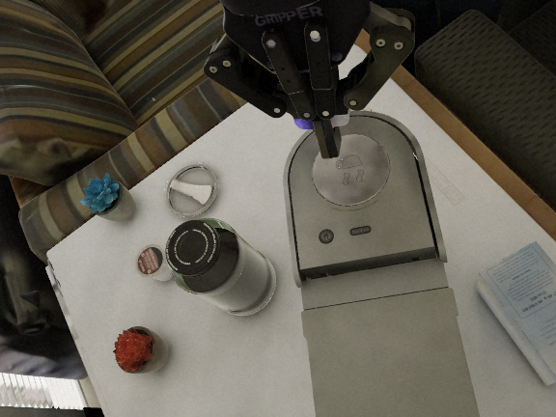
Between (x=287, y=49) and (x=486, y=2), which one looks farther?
(x=486, y=2)

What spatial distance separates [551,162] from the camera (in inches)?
28.94

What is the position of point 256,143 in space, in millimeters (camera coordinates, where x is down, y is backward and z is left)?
(-101, -820, 34)

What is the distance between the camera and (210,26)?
126.6 centimetres

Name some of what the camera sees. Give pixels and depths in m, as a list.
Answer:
- potted blue succulent [104,199]: 0.787 m
- light blue box [526,304]: 0.552 m
- dark jar [234,268]: 0.591 m

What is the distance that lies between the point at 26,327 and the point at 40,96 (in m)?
0.486

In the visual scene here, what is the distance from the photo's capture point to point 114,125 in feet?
3.540

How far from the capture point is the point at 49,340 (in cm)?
119.4

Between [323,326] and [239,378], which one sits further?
[239,378]

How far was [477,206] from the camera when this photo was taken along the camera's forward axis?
0.686 meters

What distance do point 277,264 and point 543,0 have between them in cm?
128.2

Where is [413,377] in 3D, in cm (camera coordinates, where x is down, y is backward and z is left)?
(11.5, -36.1, -9.2)

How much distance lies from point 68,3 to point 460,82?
1016mm

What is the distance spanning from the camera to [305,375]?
2.202 ft

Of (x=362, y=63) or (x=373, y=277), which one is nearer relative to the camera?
(x=362, y=63)

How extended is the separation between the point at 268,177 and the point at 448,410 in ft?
1.624

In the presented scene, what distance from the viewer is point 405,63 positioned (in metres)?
1.583

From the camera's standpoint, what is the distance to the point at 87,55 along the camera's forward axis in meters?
1.260
